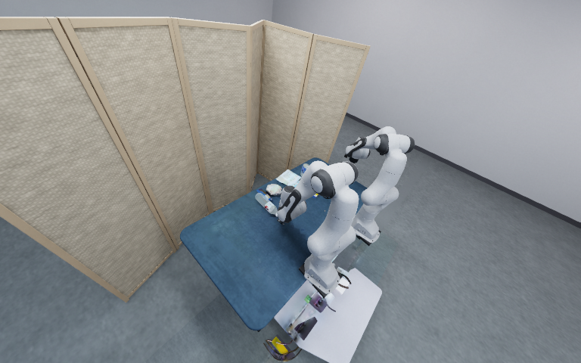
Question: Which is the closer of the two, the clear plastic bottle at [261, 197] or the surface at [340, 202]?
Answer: The surface at [340, 202].

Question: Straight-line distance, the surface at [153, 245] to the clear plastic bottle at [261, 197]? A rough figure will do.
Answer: 96 centimeters.

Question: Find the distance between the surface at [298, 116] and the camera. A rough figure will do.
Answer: 192 centimeters.

